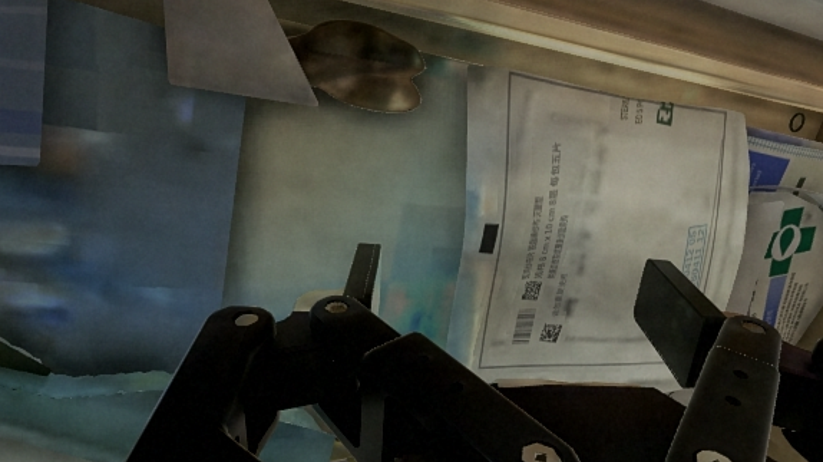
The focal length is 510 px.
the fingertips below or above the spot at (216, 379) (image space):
above
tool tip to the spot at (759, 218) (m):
0.14
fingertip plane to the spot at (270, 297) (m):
0.01
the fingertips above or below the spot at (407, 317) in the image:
above
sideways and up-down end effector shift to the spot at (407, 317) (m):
0.03 left and 0.04 down
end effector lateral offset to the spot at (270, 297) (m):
0.08 left
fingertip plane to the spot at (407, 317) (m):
0.03
